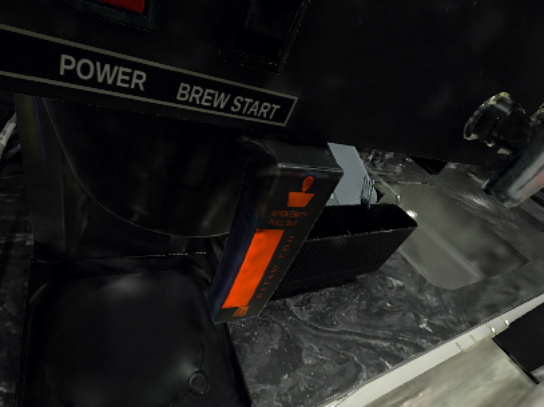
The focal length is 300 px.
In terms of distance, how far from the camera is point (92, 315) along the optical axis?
331 millimetres

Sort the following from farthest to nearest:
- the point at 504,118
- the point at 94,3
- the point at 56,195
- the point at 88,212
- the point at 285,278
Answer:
the point at 285,278 > the point at 88,212 > the point at 56,195 > the point at 504,118 > the point at 94,3

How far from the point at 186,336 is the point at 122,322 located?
0.078m

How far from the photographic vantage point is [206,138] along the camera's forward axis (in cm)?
10.5

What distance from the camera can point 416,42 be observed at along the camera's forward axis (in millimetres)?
87

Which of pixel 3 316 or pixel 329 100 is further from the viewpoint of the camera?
pixel 3 316

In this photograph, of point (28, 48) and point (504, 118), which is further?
point (504, 118)

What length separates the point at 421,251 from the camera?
1090mm

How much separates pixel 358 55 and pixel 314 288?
486mm

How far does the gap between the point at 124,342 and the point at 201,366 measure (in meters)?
0.091

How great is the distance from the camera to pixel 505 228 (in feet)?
3.686

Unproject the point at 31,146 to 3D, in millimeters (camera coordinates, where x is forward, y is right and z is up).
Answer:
(267, -226, 53)

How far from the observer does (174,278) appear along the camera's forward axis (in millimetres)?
416

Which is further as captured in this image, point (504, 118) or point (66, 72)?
point (504, 118)

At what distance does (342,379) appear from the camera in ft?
1.350

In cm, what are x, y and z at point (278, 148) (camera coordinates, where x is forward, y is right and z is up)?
(8.7, 0.1, 1.5)

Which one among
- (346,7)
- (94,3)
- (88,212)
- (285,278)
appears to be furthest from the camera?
(285,278)

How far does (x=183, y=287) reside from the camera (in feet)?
1.346

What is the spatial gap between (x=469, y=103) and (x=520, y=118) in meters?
0.016

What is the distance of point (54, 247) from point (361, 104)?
14.92 inches

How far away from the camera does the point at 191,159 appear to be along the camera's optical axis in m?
0.112

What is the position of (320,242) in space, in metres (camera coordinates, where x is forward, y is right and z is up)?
(0.381, 0.056, -0.050)

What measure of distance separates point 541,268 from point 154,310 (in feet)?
3.657
